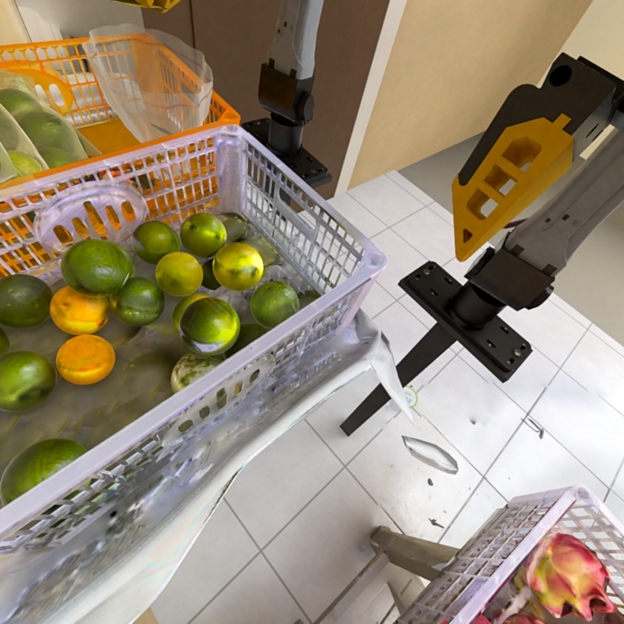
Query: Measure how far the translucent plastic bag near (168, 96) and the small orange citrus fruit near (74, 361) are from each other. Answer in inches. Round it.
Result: Just about 13 inches.
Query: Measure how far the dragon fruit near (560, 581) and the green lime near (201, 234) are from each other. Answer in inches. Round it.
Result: Just about 26 inches.
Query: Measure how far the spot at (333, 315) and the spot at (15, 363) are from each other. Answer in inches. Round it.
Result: Just about 12 inches.
